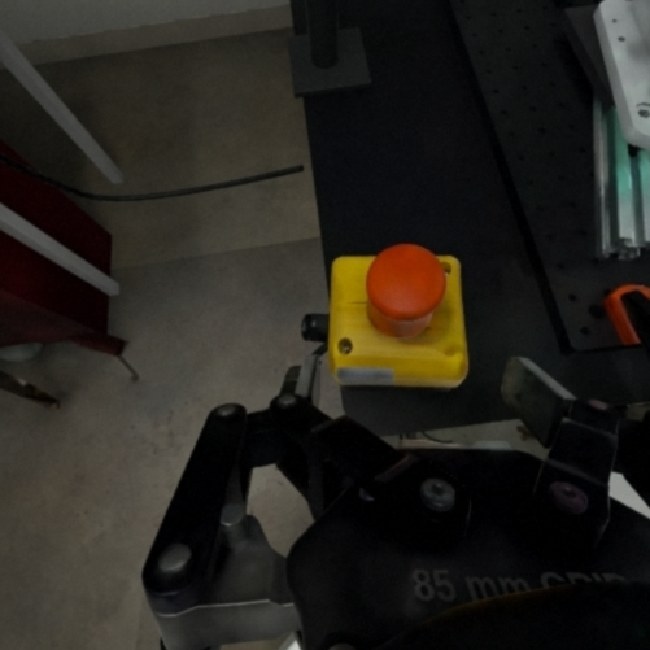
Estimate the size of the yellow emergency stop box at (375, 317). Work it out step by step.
Actual size ≈ 10.1 cm
Edge pixels: (303, 317), (463, 317)
Size in the image = 463 - 303 = 160 px
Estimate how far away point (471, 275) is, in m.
0.26
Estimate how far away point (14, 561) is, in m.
0.91
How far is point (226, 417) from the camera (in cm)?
10.2
